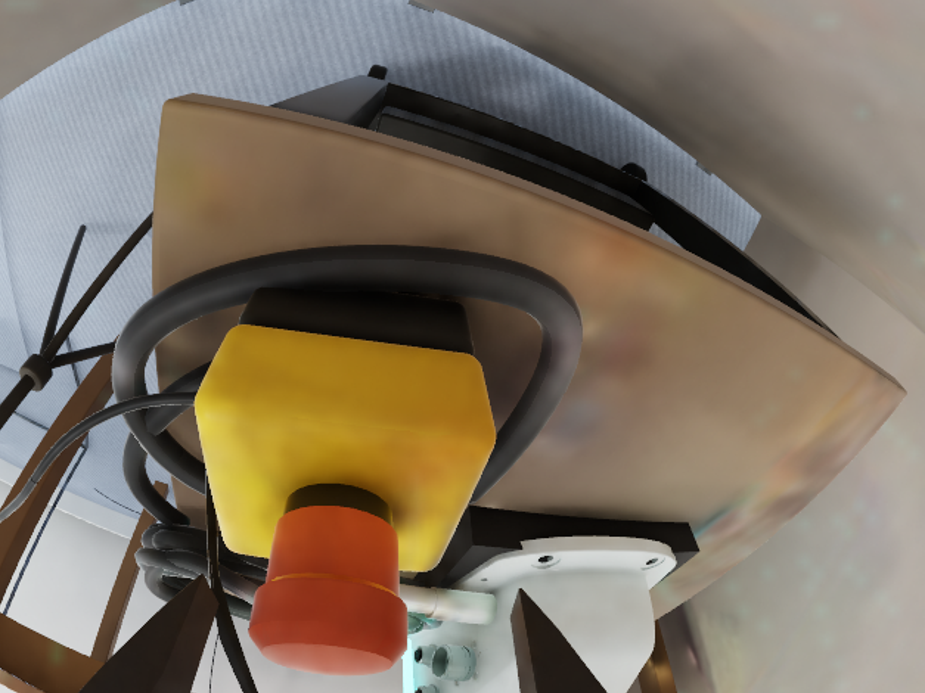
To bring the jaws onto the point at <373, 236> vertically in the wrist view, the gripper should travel three inches up.
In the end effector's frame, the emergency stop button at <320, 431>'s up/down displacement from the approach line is two inches up.
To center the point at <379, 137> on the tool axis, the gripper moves zero inches to the right and four inches up.
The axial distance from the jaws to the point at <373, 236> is three inches.
